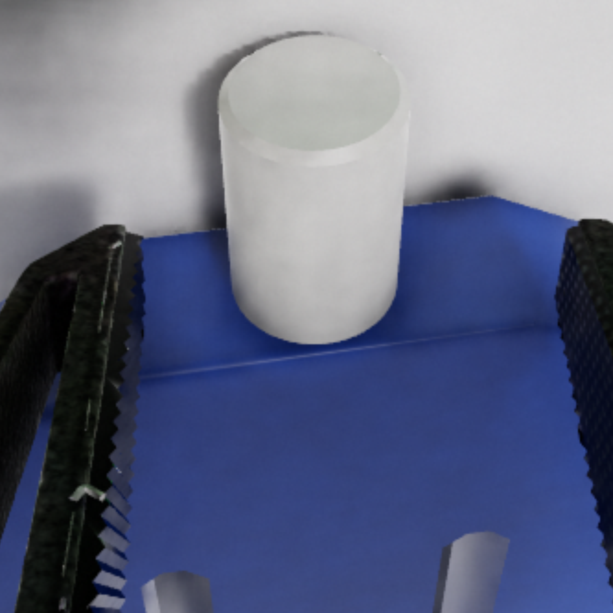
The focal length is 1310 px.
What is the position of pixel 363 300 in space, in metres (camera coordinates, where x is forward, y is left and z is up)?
(0.135, -0.006, 0.001)

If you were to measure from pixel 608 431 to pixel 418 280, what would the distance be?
1.58 inches

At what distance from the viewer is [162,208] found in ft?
0.480

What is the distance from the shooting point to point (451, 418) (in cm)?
15.1

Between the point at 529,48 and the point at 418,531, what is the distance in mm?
65

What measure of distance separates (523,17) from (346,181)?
2.9cm

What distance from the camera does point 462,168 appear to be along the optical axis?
0.149 meters

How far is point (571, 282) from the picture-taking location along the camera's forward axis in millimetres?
120

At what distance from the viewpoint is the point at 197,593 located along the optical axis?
218mm

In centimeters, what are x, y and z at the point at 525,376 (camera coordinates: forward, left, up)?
(14.6, -2.4, -0.8)

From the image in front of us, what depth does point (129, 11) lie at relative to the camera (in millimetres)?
125

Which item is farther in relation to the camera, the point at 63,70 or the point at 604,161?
the point at 604,161

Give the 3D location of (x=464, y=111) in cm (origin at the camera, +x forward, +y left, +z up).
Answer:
(14.2, -1.7, 2.1)

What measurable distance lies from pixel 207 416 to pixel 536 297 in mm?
38

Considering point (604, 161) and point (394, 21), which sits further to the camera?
point (604, 161)

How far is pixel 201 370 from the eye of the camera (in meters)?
0.137

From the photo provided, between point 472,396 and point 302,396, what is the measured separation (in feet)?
0.064

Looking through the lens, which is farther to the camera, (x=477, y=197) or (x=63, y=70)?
(x=477, y=197)

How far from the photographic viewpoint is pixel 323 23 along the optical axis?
0.426ft

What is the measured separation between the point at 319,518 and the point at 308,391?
0.027 m

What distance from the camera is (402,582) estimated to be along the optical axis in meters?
0.180
